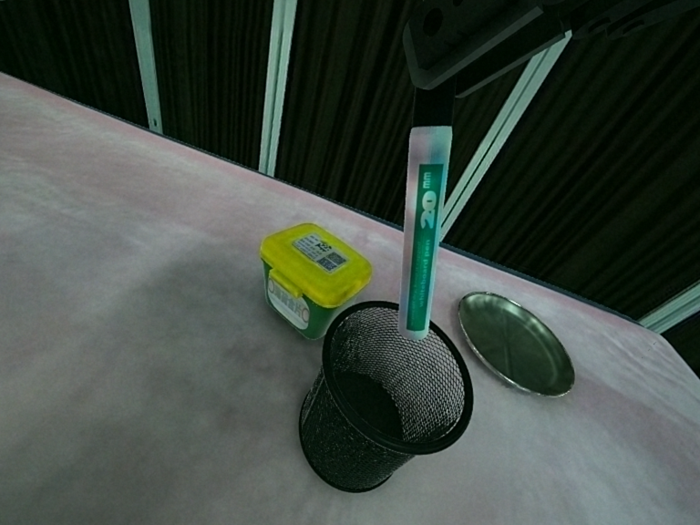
measured distance the silver metal plate at (549, 363) to the point at (153, 300)	42.7 cm
measured distance the point at (554, 519) to the black pen holder at (359, 421)	20.5 cm
measured distance the point at (453, 71) to the point at (283, 400)	22.7 cm
measured distance the point at (23, 163) to the point at (668, 364)	89.2 cm
the silver metal plate at (549, 363) depth (from camera)	32.2 cm
depth to the black pen holder at (359, 421)	12.5 cm
distant one of the point at (283, 400), the point at (453, 71)	The point at (283, 400)
